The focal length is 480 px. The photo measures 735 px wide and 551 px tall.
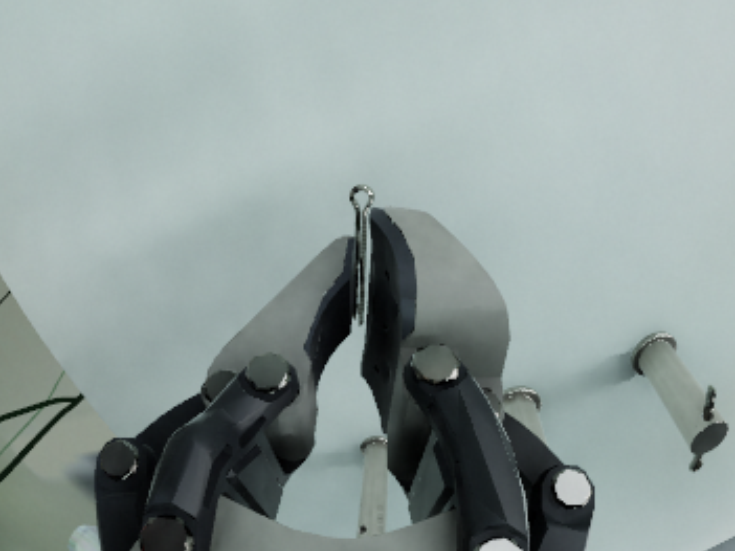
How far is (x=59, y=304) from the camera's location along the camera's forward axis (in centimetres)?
22.9

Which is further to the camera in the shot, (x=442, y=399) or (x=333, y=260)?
(x=333, y=260)

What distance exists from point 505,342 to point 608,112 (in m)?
0.133

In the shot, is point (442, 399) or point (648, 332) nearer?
point (442, 399)

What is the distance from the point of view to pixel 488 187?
0.608 ft

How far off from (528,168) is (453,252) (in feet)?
0.372

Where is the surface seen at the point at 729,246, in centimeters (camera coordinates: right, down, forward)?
(17.5, -1.0, 18.8)

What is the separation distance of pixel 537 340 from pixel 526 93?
0.112 m

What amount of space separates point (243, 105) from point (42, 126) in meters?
0.105

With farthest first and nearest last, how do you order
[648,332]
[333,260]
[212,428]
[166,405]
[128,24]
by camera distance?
1. [166,405]
2. [648,332]
3. [128,24]
4. [333,260]
5. [212,428]

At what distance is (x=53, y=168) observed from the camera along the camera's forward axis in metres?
0.193

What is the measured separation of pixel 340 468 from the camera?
0.263m

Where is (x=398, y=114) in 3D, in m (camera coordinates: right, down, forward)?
(0.012, -0.061, 0.175)

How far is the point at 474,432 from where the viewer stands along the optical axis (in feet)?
0.220

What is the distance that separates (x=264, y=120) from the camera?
179 mm

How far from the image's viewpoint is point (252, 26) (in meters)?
0.162

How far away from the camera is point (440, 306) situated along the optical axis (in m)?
0.081
